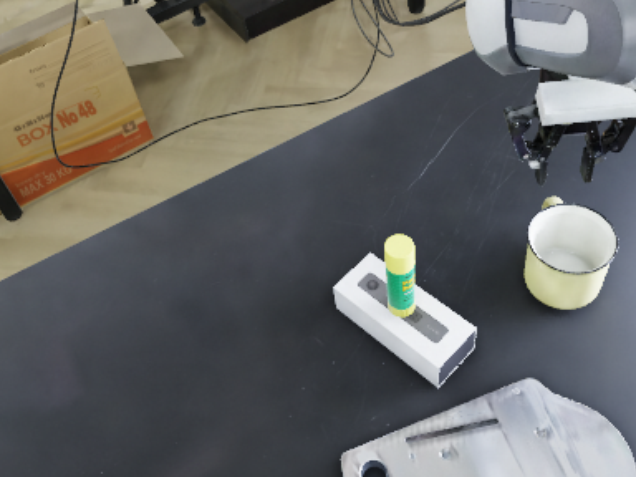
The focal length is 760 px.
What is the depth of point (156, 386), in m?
0.870
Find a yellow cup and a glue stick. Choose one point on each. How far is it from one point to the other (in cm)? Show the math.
Yellow cup: pixel (572, 254), depth ≈ 91.1 cm
Glue stick: pixel (395, 282), depth ≈ 79.0 cm
Offset in the image plane ≈ 22.6 cm
Depth offset = 91.1 − 79.0 = 12.1 cm
Straight-line distance = √(offset in the image plane² + depth offset²) = √(22.6² + 12.1²) = 25.6 cm
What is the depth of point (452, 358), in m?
0.817
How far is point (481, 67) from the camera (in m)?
1.155
